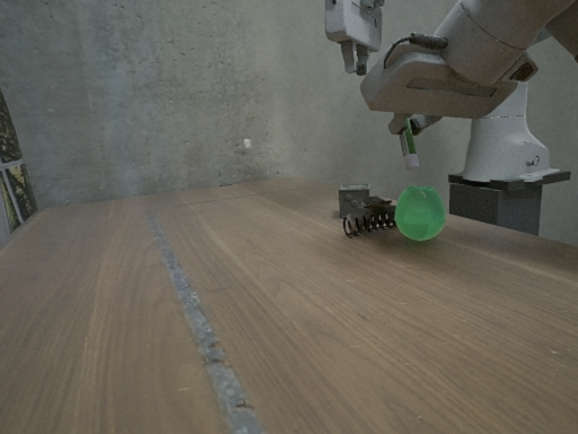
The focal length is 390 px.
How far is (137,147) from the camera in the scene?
1103 millimetres

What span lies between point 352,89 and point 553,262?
3.291 ft

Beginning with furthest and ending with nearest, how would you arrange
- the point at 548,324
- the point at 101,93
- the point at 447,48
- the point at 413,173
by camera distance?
the point at 413,173 > the point at 101,93 > the point at 447,48 > the point at 548,324

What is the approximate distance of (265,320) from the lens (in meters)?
0.37

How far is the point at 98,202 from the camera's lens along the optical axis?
3.493ft

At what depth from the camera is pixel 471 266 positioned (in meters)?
0.46

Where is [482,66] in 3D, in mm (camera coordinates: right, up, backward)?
(200, 155, -407)

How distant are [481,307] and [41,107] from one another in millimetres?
1091

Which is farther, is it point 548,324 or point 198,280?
point 198,280

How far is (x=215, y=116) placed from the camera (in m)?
1.17

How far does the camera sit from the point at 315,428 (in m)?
0.23

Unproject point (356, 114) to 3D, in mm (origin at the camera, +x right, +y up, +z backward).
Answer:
(230, 349, -1348)

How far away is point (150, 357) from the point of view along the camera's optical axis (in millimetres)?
321

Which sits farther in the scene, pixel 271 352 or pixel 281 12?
pixel 281 12

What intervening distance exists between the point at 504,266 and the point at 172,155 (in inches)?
36.79

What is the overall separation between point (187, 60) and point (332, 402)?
1.07m

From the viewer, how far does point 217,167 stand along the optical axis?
1.20 metres
